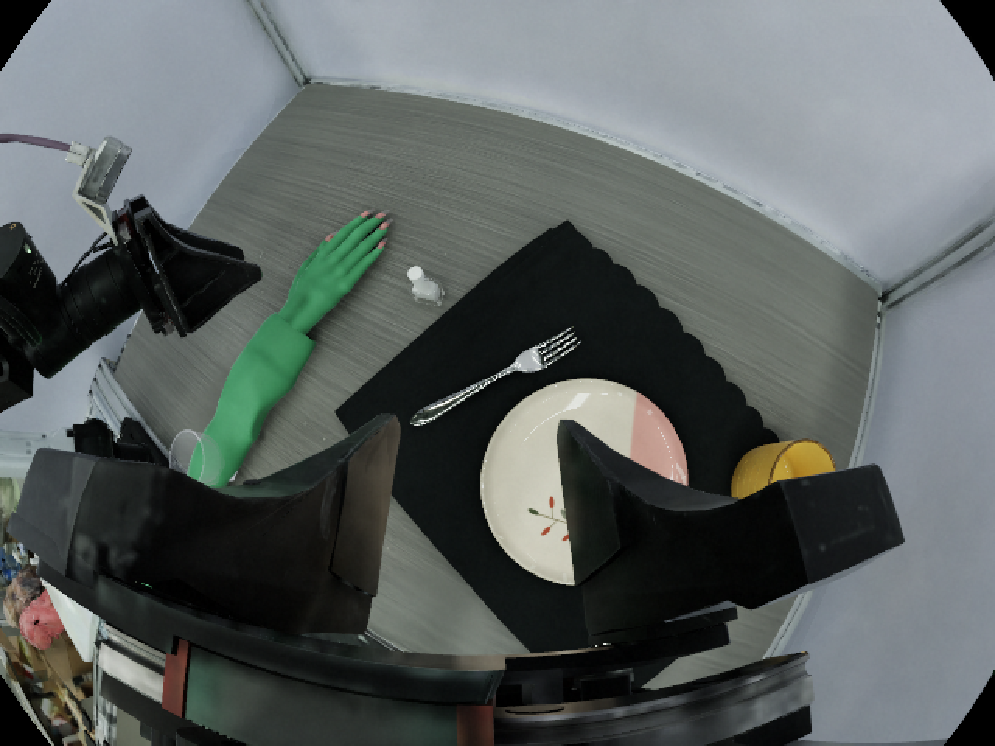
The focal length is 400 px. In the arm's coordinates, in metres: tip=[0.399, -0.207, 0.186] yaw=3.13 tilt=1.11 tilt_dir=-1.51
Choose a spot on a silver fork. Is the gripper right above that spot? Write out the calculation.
Silver fork: pixel (527, 362)
Where the gripper would land: (519, 448)
Gap right in the image ~ 0.010 m
Gap up in the image ~ 0.088 m
Image right, in the arm's axes = (cos(yaw), sin(yaw)) = (cos(3.13), sin(3.13)) = (-1.000, 0.012)
Image up, in the arm's axes = (-sin(yaw), cos(yaw)) = (-0.012, -1.000)
Move = gap right * image right + gap up * image up = 0.010 * (-1.000, 0.012) + 0.088 * (-0.012, -1.000) = (-0.011, -0.088) m
Goal = tip + move = (0.399, -0.207) + (-0.011, -0.088) = (0.388, -0.295) m
Length of the move = sqrt((-0.011)**2 + (-0.088)**2) = 0.089 m
Lined up (within 0.02 m)? 0.089 >= 0.02, so no
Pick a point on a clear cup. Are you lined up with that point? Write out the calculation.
Clear cup: pixel (212, 453)
Where the gripper would land: (519, 448)
Gap right in the image ~ -0.354 m
Gap up in the image ~ -0.020 m
Image right, in the arm's axes = (cos(yaw), sin(yaw)) = (cos(3.13), sin(3.13)) = (-1.000, 0.012)
Image up, in the arm's axes = (-sin(yaw), cos(yaw)) = (-0.012, -1.000)
Move = gap right * image right + gap up * image up = -0.354 * (-1.000, 0.012) + (-0.020) * (-0.012, -1.000) = (0.354, 0.016) m
Goal = tip + move = (0.399, -0.207) + (0.354, 0.016) = (0.753, -0.191) m
Length of the move = sqrt(0.354**2 + 0.016**2) = 0.354 m
Lined up (within 0.02 m)? 0.354 >= 0.02, so no
